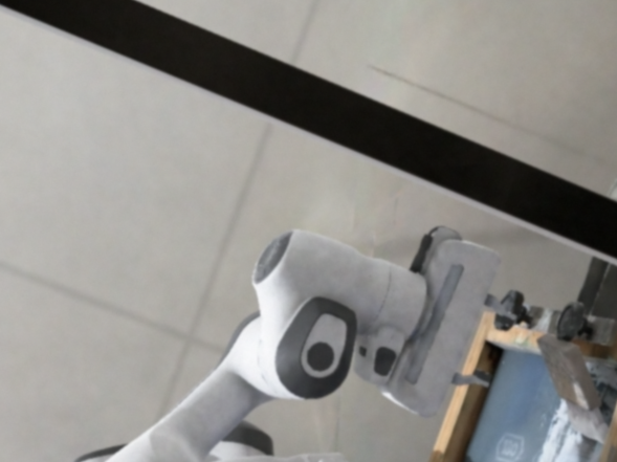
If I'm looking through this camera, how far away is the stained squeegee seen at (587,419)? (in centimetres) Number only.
449
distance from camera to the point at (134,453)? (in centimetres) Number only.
432
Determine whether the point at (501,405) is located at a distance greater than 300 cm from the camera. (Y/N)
Y.
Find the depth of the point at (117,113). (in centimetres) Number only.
495
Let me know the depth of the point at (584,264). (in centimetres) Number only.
516
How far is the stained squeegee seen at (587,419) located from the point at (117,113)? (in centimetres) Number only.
80
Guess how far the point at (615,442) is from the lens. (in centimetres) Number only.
440
